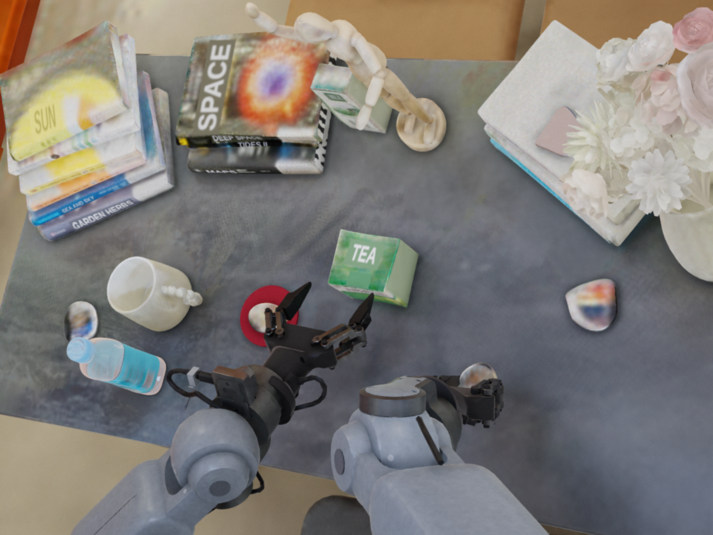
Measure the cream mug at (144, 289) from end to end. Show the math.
Physical size ~ 11.7 cm
Opposite edges: (112, 273), (187, 311)
Size in pixels = sqrt((187 - 112)**2 + (311 - 273)**2) = 84 px
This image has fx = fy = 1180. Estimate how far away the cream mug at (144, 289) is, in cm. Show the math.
Distance = focal length * physical size / size in pixels = 1180 * 11.7 / 84 = 164.4 cm
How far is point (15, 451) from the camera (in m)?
2.677
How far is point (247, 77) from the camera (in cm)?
168.1
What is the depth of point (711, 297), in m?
1.365
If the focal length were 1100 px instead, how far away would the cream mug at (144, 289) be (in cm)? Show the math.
Distance = focal length * physical size / size in pixels = 1100 * 11.7 / 84 = 153.2 cm
